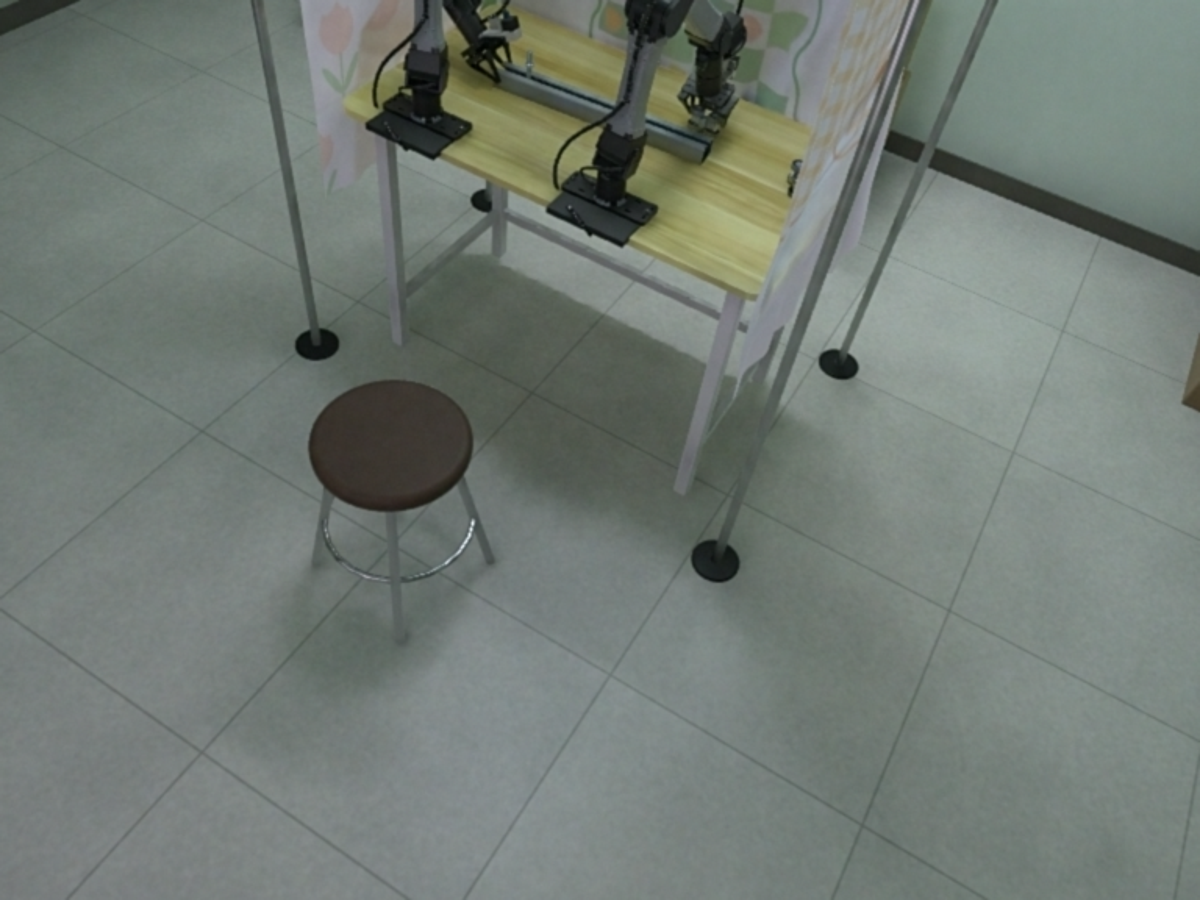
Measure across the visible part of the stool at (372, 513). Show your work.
Physical size ≈ 34.0 cm
Opposite edges: (317, 523), (471, 496)
Size in pixels = √((471 - 317)² + (523 - 496)²) = 156 px
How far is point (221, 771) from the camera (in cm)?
189.9
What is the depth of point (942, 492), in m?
2.543
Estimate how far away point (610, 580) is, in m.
2.268
